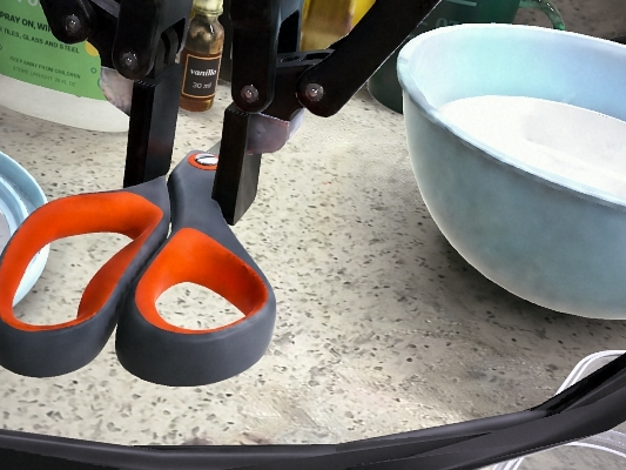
Roughly how far is the spot at pixel (496, 381) from the large light blue bowl seen at (579, 256) in the actual scene? Reply in plain English. Answer: The distance from the spot at pixel (496, 381) to the large light blue bowl seen at (579, 256) is 2.6 inches.
How far does the spot at pixel (446, 121) lie from the point of view of this shot? Reply in plain English. Answer: From the viewpoint of this photo, the spot at pixel (446, 121) is 17.1 inches away.
The large light blue bowl seen at (579, 256) is less than 7.6 inches from camera, true? Answer: No
